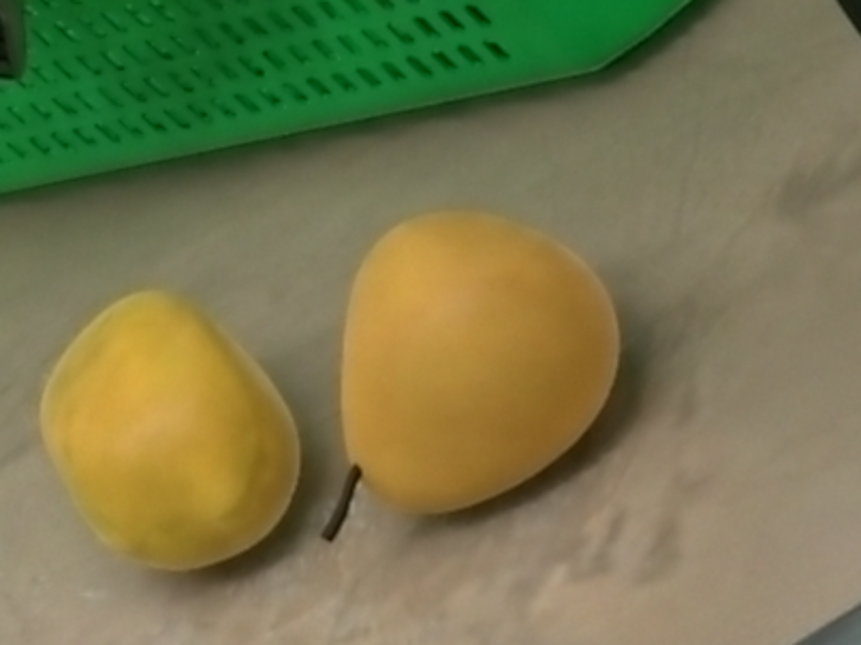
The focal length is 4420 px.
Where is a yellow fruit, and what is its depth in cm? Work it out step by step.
Pixel: (430, 319)
Edge pixels: (462, 508), (496, 218)
Size in the image = sqrt((496 - 462)^2 + (508 - 218)^2) = 292 px
True size: about 5.8 cm
Depth = focal length * true size / size in the image = 4420 * 5.8 / 292 = 87.8 cm
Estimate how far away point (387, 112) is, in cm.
100.8
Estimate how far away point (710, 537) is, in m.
0.847
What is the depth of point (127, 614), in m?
0.942
